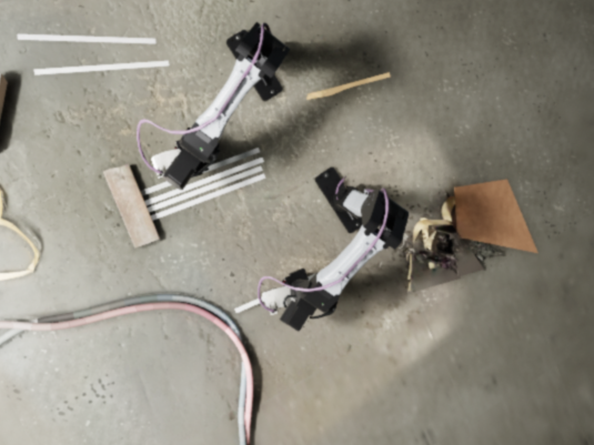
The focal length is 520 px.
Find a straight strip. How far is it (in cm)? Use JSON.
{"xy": [58, 71], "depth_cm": 136.0}
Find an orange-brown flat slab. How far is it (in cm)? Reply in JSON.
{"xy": [500, 223], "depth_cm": 171.7}
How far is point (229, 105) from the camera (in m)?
1.11
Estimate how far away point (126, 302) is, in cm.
138.9
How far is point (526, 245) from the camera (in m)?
1.75
